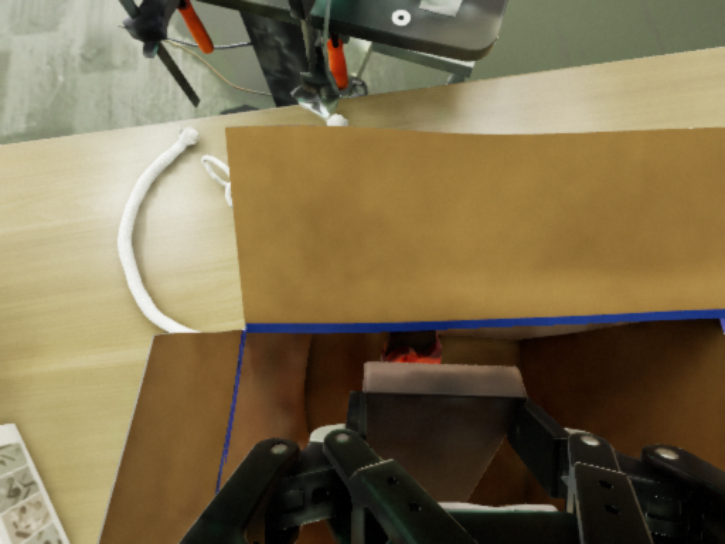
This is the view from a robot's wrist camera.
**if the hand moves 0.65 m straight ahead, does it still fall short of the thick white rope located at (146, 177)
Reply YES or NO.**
NO

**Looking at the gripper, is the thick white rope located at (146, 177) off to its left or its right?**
left

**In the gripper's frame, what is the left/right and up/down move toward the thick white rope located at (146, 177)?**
left 0.295 m / up 0.156 m

